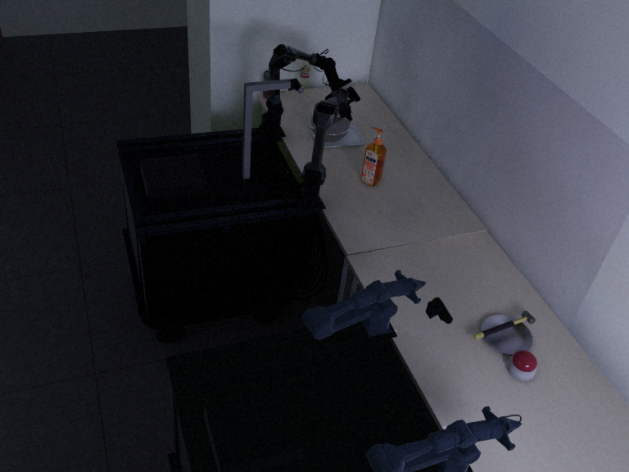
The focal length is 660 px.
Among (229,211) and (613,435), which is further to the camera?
(229,211)

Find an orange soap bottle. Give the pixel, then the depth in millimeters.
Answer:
(372, 165), 3098 millimeters

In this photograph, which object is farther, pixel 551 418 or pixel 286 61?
pixel 286 61

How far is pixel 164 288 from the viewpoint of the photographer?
296.6cm

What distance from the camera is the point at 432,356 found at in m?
2.42

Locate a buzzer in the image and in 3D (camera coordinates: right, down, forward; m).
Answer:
[523,359], at (0.748, 0.440, 2.355)

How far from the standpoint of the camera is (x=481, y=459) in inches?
83.58

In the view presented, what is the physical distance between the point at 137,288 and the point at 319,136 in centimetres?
117.0

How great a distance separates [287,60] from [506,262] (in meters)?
1.37

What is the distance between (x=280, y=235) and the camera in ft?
9.85

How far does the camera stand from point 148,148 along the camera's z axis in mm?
3177

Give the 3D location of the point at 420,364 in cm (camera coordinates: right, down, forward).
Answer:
(38.5, 46.5, 239.2)

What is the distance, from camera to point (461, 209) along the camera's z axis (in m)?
3.10

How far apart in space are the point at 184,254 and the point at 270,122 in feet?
2.84

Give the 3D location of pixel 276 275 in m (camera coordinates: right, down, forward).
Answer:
(-0.183, 0.191, 3.167)

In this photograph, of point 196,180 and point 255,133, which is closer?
point 196,180

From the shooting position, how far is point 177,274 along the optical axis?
2.94 meters

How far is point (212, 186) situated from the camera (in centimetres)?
304.7

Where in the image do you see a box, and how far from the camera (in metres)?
[189,170], 3.002 metres

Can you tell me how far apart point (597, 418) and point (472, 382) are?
43.8cm
